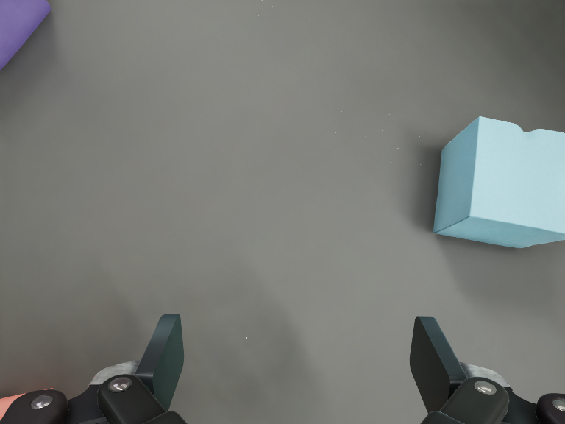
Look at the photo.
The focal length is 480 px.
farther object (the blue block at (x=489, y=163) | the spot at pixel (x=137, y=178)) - the spot at pixel (x=137, y=178)
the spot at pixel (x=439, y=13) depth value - 348 mm
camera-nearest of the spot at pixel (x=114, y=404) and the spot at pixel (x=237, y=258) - the spot at pixel (x=114, y=404)
